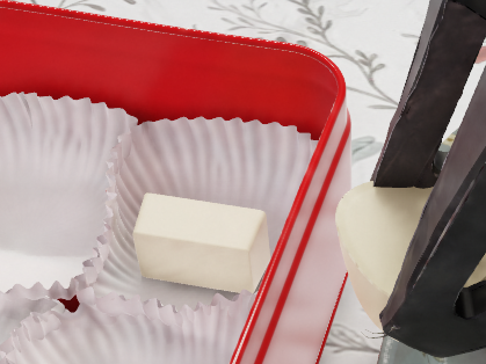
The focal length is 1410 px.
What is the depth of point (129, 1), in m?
0.495
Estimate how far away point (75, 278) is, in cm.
36.6
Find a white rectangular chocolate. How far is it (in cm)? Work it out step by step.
Location: (180, 237)
Endpoints: (133, 233), (269, 254)
Size in the image = √((269 − 133)² + (254 − 233)²) = 138 px
True size ≈ 3.8 cm
Distance from the camera = focal length × true size / size in the image = 1410 × 3.8 / 138 = 38.8 cm
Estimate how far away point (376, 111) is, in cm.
44.9
